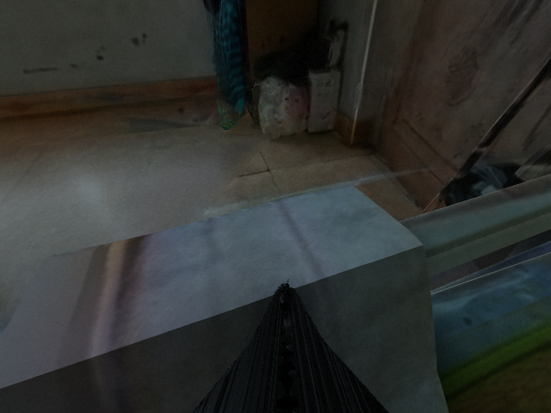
What's the depth of point <295, 206> in this frame? In cm, please. 14.7 centimetres
Quick one: depth of point <9, 327>? In cm, please. 9.7 centimetres
How far is point <361, 338> from where the picture was taken? In cm, please. 10.7 centimetres
I'd like to know the distance between point <9, 327> and point <295, 206>. In cm, please. 12.5 centimetres
Point <183, 324> — depth? In cm, please. 9.4 centimetres
Tell me which of point <245, 237> and point <171, 293> is more distant from the lens. Point <245, 237>
